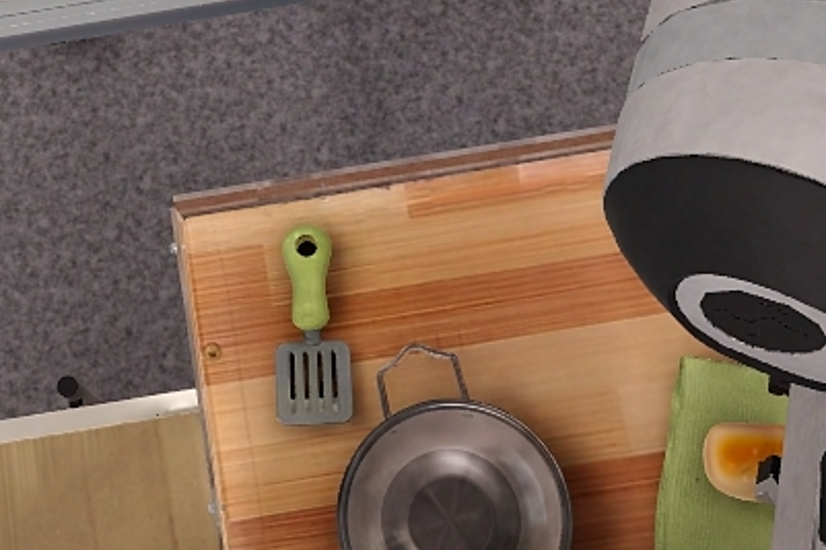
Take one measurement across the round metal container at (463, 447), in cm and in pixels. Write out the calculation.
Physical span ≈ 8.0 cm
Endpoints: (358, 447), (547, 447)
Span in pixels = 547 − 358 = 189 px
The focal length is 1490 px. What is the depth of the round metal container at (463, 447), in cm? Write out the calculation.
Depth = focal length × physical span ÷ span in pixels = 1490 × 8.0 ÷ 189 = 63.1 cm
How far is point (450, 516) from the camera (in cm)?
65.4
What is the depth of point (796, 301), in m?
0.362
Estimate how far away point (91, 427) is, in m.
0.786
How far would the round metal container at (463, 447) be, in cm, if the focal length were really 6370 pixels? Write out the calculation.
Depth = focal length × physical span ÷ span in pixels = 6370 × 8.0 ÷ 189 = 269.6 cm
